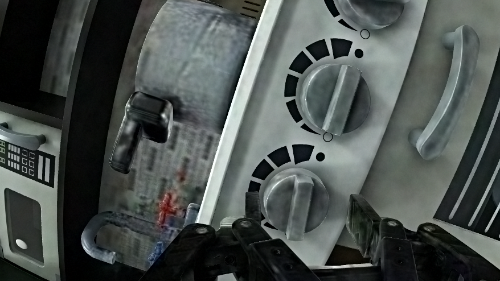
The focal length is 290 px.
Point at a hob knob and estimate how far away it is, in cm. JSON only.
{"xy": [292, 213], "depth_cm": 17.0}
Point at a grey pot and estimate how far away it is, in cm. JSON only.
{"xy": [205, 83], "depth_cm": 22.0}
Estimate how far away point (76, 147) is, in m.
0.336
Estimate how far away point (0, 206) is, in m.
0.343
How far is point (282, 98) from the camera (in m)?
0.170
